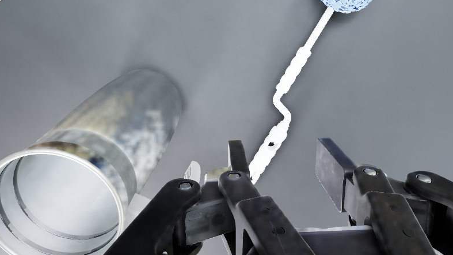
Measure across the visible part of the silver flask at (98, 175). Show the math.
True size ≈ 18.3 cm
Edge pixels: (0, 246), (179, 117)
Apparent size = sqrt((179 - 0)^2 + (246 - 117)^2) = 221 px
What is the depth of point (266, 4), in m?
0.368
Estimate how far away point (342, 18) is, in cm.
37.4
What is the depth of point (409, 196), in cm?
11.6
